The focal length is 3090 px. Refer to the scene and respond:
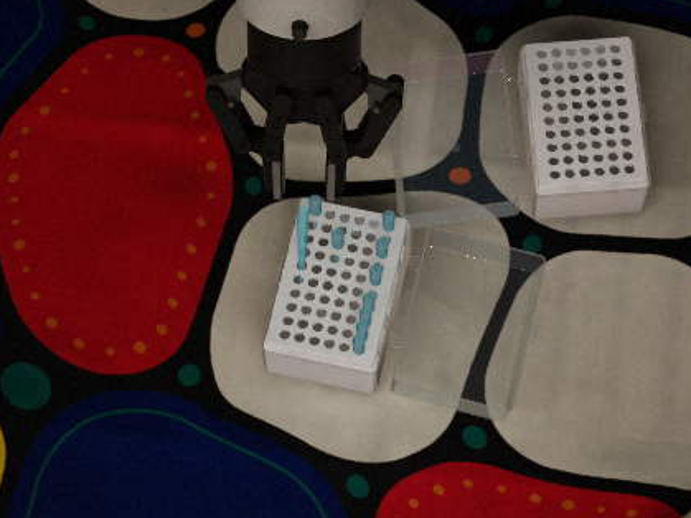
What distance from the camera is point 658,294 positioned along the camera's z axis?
2.217 m

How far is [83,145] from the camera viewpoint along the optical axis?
226.6 centimetres

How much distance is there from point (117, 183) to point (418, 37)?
9.83 inches

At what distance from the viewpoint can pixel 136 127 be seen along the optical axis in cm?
227.1

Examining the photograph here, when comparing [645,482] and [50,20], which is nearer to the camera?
[645,482]

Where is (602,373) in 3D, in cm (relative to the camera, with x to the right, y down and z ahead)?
(18.3, 8.1, 219.5)

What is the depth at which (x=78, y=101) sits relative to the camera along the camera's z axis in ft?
7.477

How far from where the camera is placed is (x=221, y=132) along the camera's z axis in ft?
7.441

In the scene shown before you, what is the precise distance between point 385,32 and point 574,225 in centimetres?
20.7

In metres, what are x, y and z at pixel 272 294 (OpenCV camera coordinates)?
(-0.052, 0.025, 2.220)

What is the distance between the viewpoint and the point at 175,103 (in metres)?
2.278

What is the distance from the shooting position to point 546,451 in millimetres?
2174

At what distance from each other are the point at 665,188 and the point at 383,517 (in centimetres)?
32.3

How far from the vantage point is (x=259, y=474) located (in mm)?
2169

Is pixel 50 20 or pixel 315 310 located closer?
pixel 315 310

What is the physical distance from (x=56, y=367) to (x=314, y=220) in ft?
0.698
